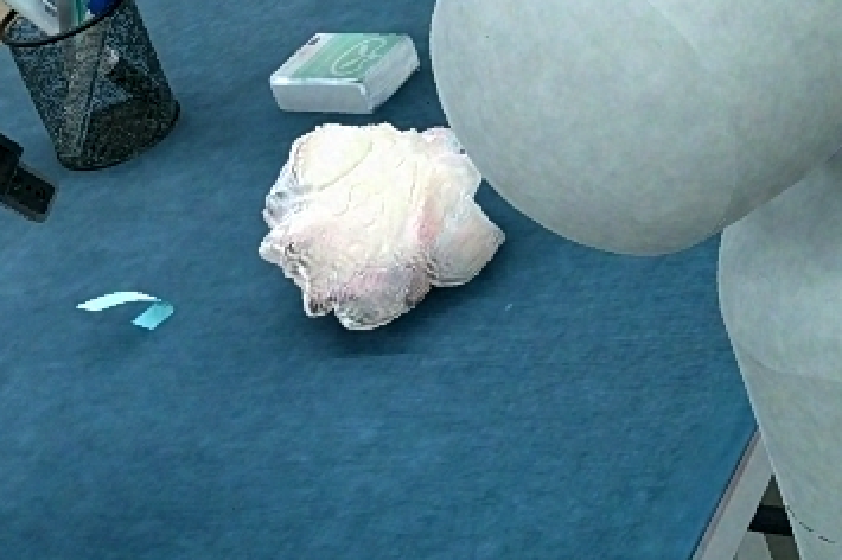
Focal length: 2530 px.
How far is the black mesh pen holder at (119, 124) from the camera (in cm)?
156.4
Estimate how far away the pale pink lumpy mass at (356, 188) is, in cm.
128.4
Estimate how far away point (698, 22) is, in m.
0.607
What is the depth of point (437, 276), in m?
1.262
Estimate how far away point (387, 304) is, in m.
1.247
